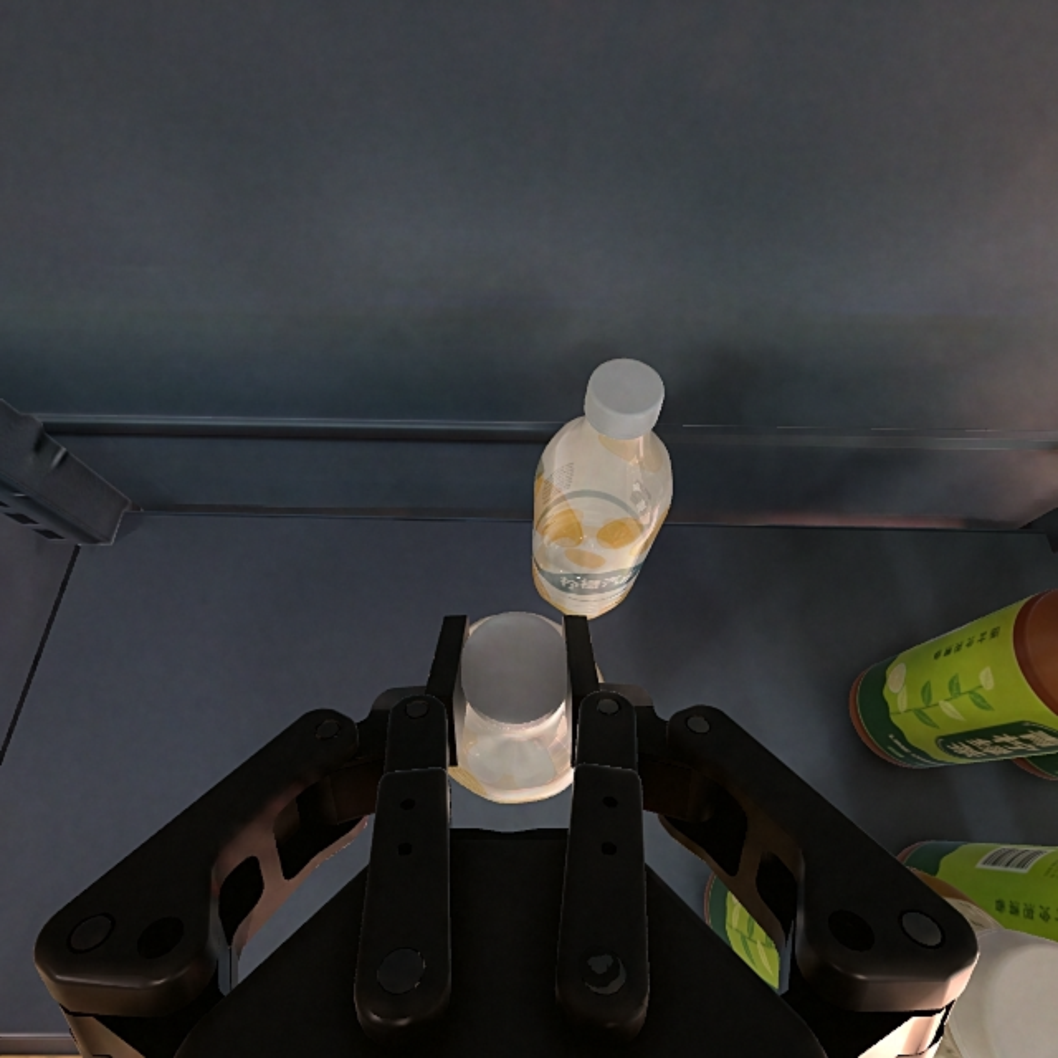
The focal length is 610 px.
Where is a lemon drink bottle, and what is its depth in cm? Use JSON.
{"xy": [600, 470], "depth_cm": 25.9}
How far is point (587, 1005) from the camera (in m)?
0.074
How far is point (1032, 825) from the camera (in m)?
0.356
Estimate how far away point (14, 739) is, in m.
0.372
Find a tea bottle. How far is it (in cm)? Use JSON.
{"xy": [931, 706], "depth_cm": 30.2}
